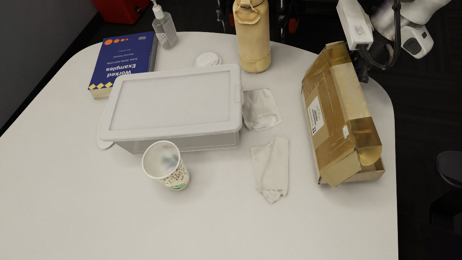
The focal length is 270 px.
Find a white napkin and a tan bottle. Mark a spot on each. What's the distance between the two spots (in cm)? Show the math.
White napkin: at (267, 160), depth ≈ 66.5 cm
Tan bottle: at (251, 53), depth ≈ 75.8 cm
Gap in the image plane ≈ 28.7 cm
Depth gap = 75.8 - 66.5 = 9.3 cm
Straight-line distance = sqrt(gap in the image plane^2 + depth gap^2) = sqrt(28.7^2 + 9.3^2) = 30.2 cm
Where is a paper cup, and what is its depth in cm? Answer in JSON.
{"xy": [156, 162], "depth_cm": 63.1}
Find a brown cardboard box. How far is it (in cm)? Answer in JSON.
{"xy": [339, 160], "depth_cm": 50.2}
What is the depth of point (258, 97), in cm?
76.7
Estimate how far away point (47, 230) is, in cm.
65.5
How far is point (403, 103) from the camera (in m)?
1.533
